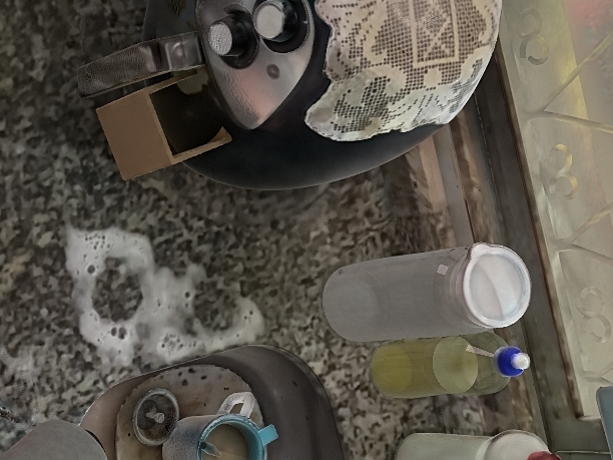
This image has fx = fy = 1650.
Question: What's the range from the camera to the white lace doily near column 444, row 35?
[A] 3.18 meters
[B] 1.48 meters
[C] 6.87 meters
[D] 14.83 meters
Answer: B

Question: The clear jug near column 415, row 295 — depth?
[A] 1.61 meters
[B] 7.70 meters
[C] 3.53 meters
Answer: A

Question: What's the distance from my viewpoint to the drain strainer near column 152, row 430?
[A] 1.82 meters
[B] 3.80 meters
Answer: A

